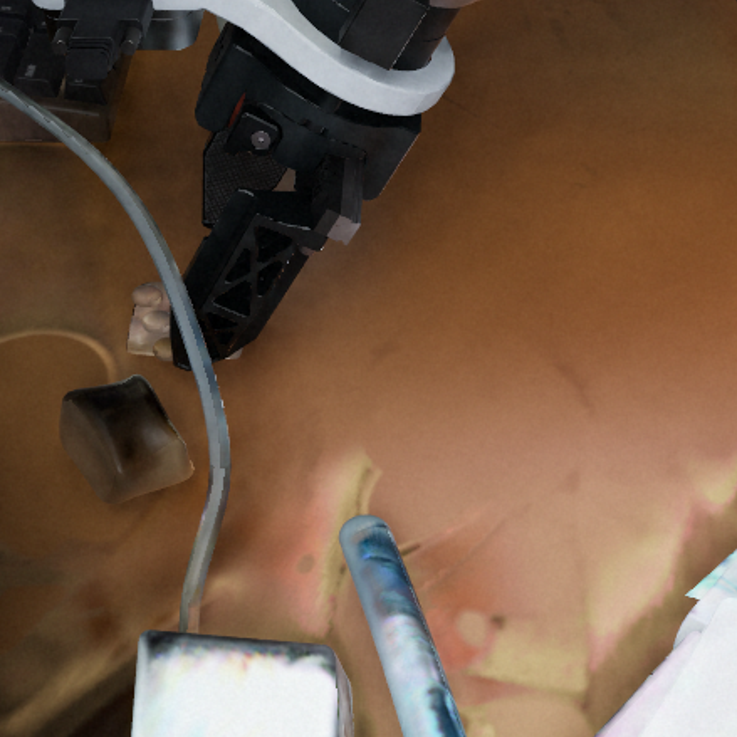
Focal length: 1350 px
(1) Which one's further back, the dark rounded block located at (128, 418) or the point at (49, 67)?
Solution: point at (49, 67)
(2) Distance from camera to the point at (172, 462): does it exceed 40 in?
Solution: no
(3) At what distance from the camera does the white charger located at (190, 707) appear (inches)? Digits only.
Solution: 12.7
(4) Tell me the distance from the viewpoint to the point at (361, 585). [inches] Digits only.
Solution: 14.7
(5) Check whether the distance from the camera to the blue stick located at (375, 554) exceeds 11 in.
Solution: yes
